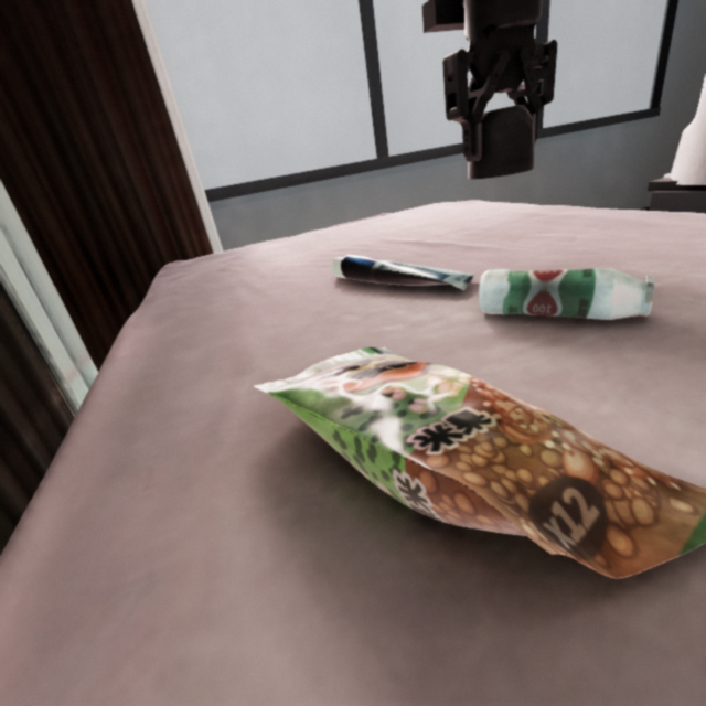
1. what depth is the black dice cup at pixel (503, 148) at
It's roughly 421 mm from the lens.
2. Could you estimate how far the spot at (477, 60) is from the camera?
The spot at (477, 60) sits about 394 mm away.
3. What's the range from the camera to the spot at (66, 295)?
Close to 725 mm.
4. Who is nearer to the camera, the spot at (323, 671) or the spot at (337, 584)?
The spot at (323, 671) is closest.
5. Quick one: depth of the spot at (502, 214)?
Depth: 709 mm.
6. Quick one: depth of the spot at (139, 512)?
The spot at (139, 512) sits about 184 mm away.
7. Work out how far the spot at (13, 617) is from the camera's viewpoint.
About 145 mm from the camera.
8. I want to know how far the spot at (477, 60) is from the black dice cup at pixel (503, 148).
About 91 mm, straight-line.
